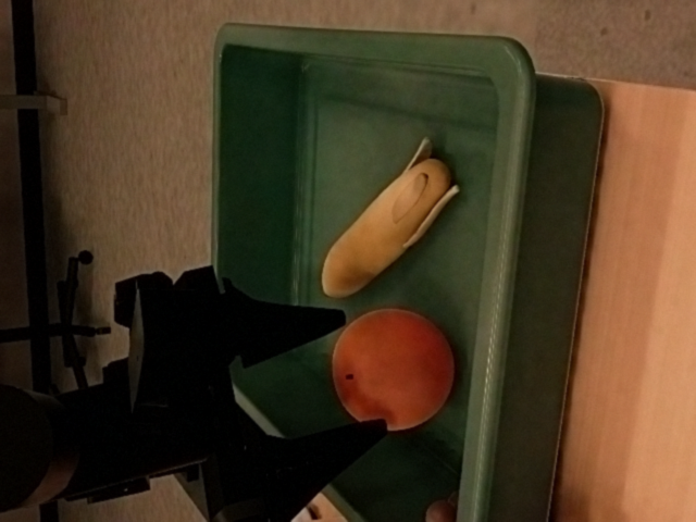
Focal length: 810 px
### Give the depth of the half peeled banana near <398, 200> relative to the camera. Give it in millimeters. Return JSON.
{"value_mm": 476}

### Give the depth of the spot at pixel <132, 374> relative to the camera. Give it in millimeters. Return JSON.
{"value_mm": 435}

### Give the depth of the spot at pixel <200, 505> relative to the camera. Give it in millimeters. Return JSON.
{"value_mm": 961}

